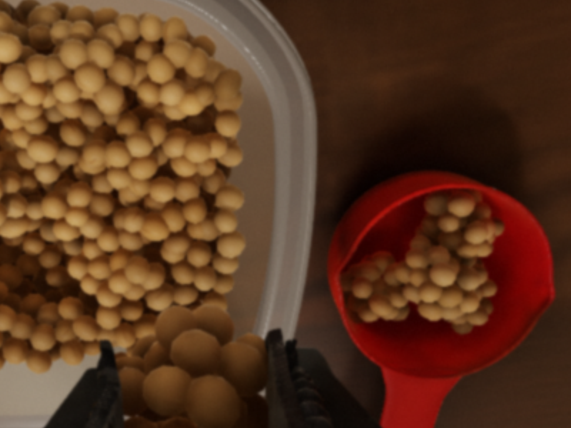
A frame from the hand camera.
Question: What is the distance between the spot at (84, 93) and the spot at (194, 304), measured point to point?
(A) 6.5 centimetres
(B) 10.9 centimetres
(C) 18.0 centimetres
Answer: (A) 6.5 centimetres

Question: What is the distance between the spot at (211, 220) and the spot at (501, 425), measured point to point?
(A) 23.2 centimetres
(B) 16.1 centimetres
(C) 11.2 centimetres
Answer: (B) 16.1 centimetres

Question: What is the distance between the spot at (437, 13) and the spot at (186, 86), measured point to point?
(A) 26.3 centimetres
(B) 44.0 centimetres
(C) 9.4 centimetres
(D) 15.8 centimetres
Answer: (C) 9.4 centimetres

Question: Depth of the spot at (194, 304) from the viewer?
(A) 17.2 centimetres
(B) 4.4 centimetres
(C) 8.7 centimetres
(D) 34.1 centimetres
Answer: (A) 17.2 centimetres

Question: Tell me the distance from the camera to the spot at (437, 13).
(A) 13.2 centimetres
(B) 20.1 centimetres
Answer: (B) 20.1 centimetres

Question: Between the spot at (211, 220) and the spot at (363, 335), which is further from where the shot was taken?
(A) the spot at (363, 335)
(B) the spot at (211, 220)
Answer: (A) the spot at (363, 335)

